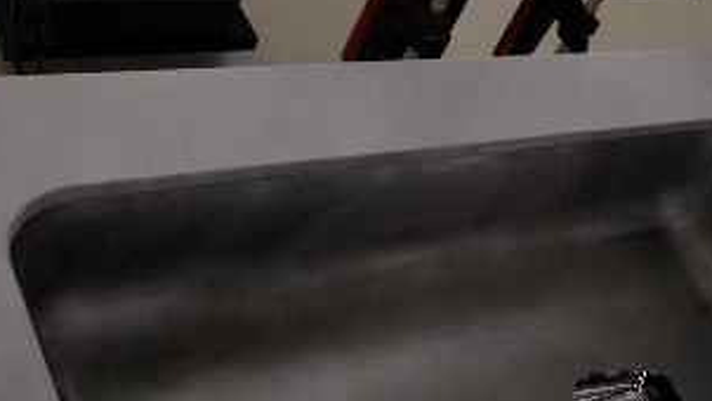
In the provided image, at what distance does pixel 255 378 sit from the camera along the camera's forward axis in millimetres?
772

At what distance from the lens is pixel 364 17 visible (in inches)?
42.80

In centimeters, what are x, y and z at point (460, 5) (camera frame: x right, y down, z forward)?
(12.4, -22.9, 120.2)

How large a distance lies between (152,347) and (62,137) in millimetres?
169

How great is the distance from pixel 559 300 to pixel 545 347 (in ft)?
0.198

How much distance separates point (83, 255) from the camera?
71.1 centimetres

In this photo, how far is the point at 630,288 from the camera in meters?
0.990

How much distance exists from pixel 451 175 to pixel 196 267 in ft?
0.726

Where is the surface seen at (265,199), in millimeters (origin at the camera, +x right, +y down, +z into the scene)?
(-65, -1, 756)

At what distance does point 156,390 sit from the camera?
2.409 ft

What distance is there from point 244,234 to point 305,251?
0.071 m

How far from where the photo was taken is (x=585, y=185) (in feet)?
3.194

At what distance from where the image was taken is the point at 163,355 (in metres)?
0.754

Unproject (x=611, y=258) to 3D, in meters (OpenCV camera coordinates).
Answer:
(0.257, 0.058, 1.006)

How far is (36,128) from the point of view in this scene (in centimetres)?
67.8

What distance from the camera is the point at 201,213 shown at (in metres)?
0.734
